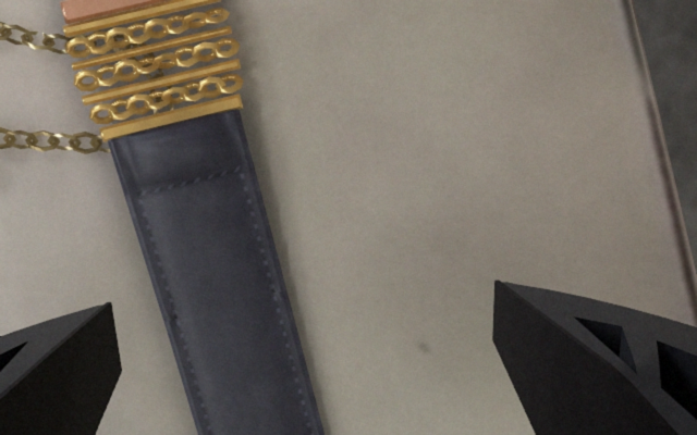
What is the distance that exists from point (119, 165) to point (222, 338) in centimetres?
5.2

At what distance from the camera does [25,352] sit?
9.9cm

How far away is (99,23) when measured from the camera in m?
0.196

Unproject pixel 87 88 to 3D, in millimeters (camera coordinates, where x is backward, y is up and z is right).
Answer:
(-200, 31, -63)

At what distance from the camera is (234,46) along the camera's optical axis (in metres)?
0.201

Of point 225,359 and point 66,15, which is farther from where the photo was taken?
point 225,359

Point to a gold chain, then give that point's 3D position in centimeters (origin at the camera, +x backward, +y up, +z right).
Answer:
(72, 140), at (-20.7, 1.9, -6.9)

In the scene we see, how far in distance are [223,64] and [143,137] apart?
0.026 meters

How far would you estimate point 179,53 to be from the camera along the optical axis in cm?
20.1

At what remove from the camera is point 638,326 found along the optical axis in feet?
0.322

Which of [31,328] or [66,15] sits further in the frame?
[66,15]

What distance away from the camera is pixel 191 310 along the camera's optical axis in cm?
21.3

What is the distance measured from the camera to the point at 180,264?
0.688ft

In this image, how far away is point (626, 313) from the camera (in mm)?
104

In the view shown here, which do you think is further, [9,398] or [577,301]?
[577,301]

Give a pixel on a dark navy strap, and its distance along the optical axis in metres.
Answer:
(176, 195), 0.205 metres

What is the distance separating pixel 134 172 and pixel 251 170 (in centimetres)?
2.8

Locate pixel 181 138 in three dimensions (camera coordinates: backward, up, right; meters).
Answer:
(-0.200, 0.019, -0.041)

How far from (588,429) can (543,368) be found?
0.044 ft
